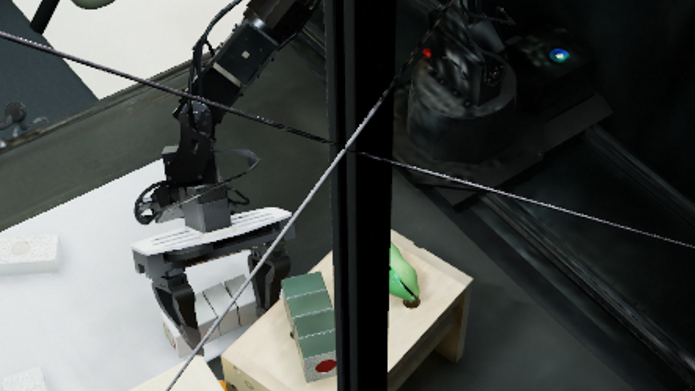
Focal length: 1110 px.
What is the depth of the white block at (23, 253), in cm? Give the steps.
True size ≈ 4.2 cm
Edge pixels: (22, 235), (25, 274)
Size in the image = √((25 - 22)² + (274 - 235)²) = 39 px
Depth = focal length · true size / size in the image = 1110 · 4.2 / 39 = 119.5 cm
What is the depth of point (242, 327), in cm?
113.5
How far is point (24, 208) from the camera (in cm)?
123.4
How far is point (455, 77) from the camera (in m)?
1.269
